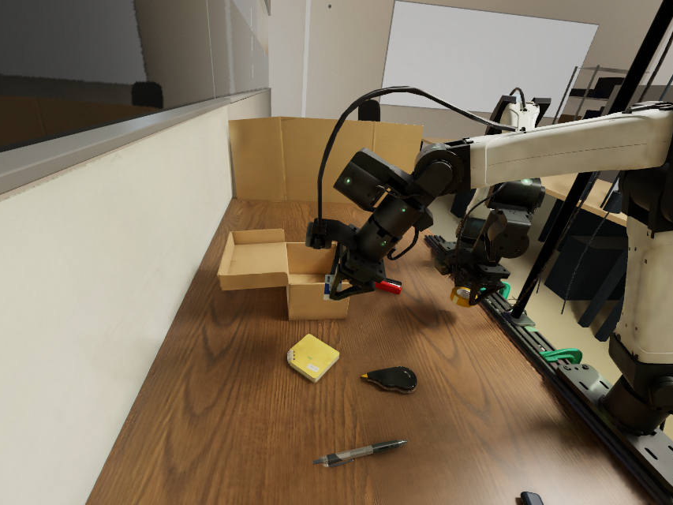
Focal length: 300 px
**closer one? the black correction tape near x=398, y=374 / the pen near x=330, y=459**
The pen.

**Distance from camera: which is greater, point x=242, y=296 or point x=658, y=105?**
Point x=242, y=296.

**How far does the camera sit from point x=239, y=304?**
696 millimetres.

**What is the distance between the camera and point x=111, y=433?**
402 millimetres.

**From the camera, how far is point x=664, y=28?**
464 millimetres.

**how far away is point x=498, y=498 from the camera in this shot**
416 millimetres.

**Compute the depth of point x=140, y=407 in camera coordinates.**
457 millimetres.

